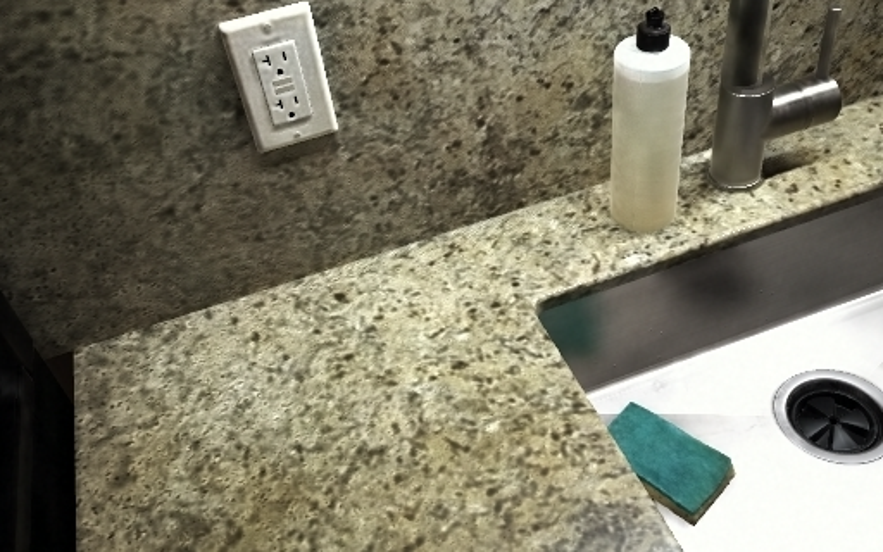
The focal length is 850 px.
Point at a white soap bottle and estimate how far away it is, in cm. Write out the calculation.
Position in the image: (652, 109)
Endpoints: (612, 131), (682, 135)
Apparent size = √((682 − 612)² + (135 − 131)²) = 70 px
Physical size ≈ 6.0 cm
Distance = focal length × physical size ÷ apparent size = 850 × 6.0 ÷ 70 = 72.9 cm
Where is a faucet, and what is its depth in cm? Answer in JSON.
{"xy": [749, 18], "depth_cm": 52.6}
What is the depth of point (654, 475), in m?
0.76
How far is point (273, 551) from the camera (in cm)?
59.8
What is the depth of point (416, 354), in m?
0.72
